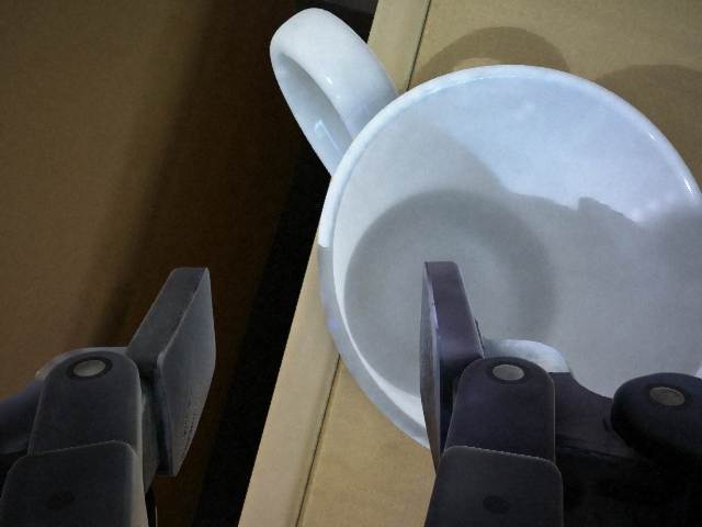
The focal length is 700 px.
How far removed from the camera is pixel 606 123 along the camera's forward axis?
0.168 m

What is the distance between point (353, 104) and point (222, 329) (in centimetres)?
53.0

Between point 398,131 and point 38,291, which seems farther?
point 38,291

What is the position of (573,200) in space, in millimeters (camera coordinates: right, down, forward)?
(66, -19, 206)

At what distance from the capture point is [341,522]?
24.1cm

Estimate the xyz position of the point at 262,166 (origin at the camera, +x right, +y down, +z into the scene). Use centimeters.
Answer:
(-8.0, -8.8, 63.3)

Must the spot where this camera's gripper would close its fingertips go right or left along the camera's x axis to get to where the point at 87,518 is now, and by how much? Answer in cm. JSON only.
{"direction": "left", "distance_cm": 1.6}

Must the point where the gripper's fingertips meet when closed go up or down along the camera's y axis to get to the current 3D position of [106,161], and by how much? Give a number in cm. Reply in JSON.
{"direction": "up", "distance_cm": 5.2}

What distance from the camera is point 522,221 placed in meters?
0.241

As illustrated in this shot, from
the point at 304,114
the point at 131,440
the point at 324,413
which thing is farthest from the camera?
the point at 324,413

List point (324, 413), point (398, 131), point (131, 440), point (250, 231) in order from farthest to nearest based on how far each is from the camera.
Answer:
1. point (250, 231)
2. point (324, 413)
3. point (398, 131)
4. point (131, 440)

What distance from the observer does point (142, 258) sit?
30.4cm

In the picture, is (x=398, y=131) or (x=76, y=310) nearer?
(x=398, y=131)

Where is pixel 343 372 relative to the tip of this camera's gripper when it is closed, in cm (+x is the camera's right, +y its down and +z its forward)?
(0.4, 3.0, 10.9)

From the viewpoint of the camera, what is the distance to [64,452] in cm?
7.0

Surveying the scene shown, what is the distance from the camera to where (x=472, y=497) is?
0.064 metres

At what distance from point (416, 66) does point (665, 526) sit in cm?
20.9

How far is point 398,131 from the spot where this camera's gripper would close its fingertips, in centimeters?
5.4

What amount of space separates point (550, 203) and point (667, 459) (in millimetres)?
147

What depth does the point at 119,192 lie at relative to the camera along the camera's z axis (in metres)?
0.294

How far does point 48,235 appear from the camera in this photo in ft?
0.948

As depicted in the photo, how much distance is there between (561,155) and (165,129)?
0.594 feet

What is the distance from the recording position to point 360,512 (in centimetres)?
24.2

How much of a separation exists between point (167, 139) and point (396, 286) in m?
0.129

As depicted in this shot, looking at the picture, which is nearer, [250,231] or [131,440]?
[131,440]

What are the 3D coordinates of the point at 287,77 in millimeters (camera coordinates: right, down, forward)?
(-17, -51, 193)
